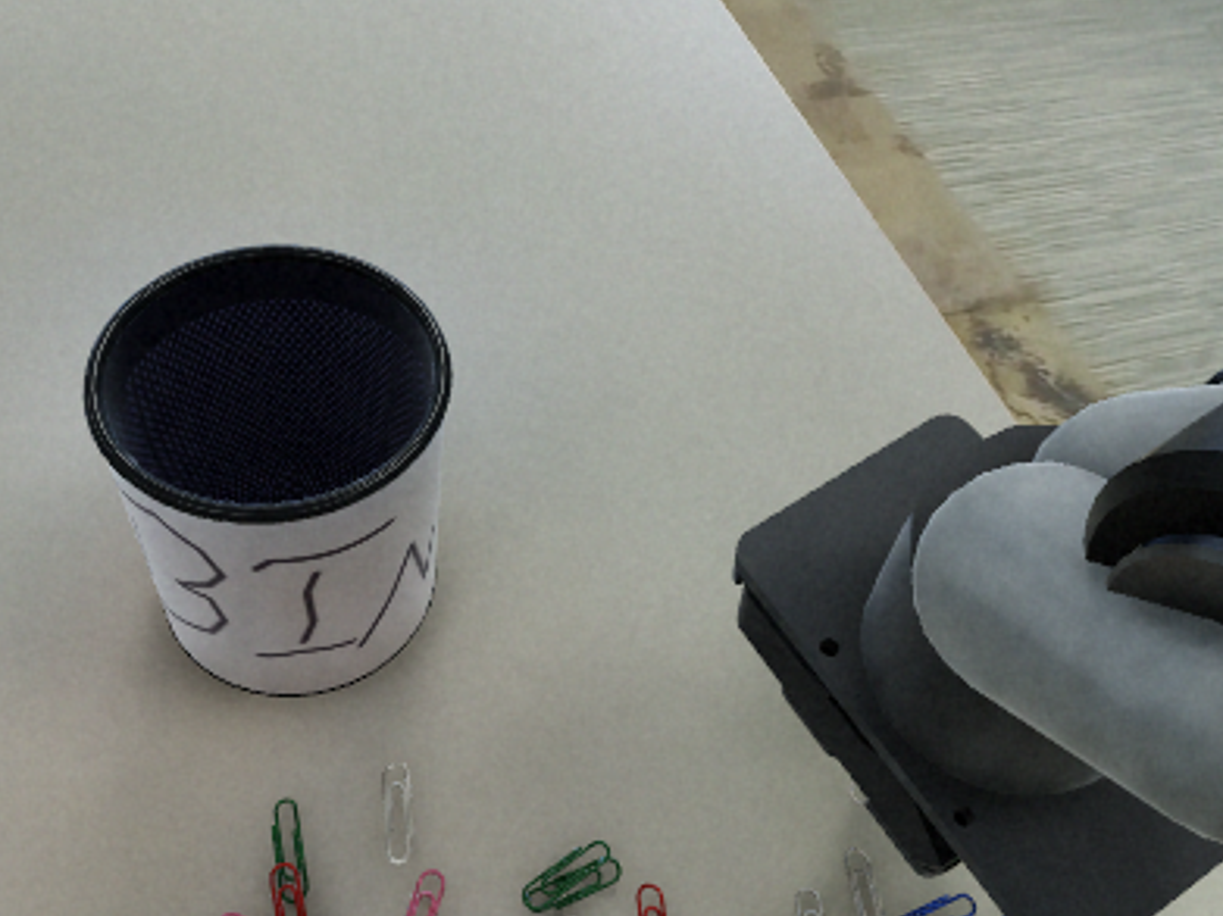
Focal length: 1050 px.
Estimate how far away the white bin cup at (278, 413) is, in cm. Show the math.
Actual size ≈ 12.3 cm
Endpoints: (213, 253), (382, 665)
Size in pixels = √((382 - 213)² + (665 - 253)²) = 445 px
Depth = focal length × actual size / size in pixels = 1050 × 12.3 / 445 = 29.0 cm
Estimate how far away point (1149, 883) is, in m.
0.193
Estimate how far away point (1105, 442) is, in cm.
16.4
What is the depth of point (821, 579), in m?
0.227
